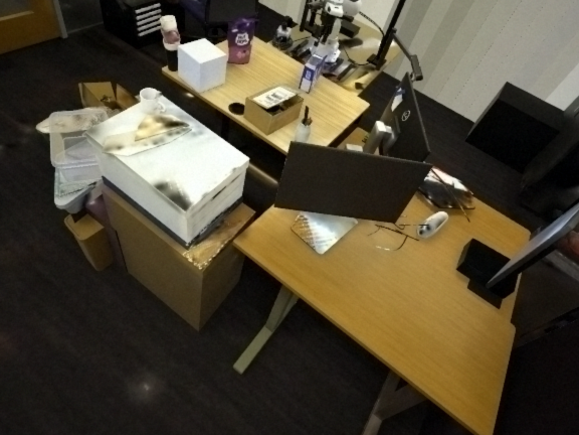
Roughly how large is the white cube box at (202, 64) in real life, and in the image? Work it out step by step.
Real size ~ 25.4 cm
Opposite edges: (202, 39), (202, 92)
Size in pixels = 92 - 39 = 53 px
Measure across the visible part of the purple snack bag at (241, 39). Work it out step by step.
Real size ~ 23.3 cm
Opposite edges: (239, 64), (244, 18)
Size in pixels = sqrt((244 - 239)**2 + (64 - 18)**2) = 46 px
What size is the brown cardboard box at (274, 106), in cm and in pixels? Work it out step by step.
Real size ~ 30.2 cm
Opposite edges: (248, 121), (304, 90)
Size in pixels = sqrt((304 - 248)**2 + (121 - 90)**2) = 64 px
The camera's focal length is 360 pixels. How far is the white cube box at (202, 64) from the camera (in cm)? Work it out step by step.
Distance from the camera = focal length * real size / size in pixels = 360 * 25.4 / 53 = 172.5 cm
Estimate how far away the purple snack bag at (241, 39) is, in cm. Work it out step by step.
Distance from the camera = focal length * real size / size in pixels = 360 * 23.3 / 46 = 182.3 cm
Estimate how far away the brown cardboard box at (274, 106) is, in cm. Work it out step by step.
Distance from the camera = focal length * real size / size in pixels = 360 * 30.2 / 64 = 169.9 cm
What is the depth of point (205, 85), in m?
1.748
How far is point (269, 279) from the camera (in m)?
2.167
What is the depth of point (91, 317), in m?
1.817
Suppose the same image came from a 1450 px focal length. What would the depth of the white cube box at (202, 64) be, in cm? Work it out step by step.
Distance from the camera = focal length * real size / size in pixels = 1450 * 25.4 / 53 = 694.9 cm
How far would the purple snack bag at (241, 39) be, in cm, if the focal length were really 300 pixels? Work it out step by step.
Distance from the camera = focal length * real size / size in pixels = 300 * 23.3 / 46 = 152.0 cm
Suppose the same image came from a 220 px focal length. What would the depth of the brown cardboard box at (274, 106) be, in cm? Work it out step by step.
Distance from the camera = focal length * real size / size in pixels = 220 * 30.2 / 64 = 103.8 cm
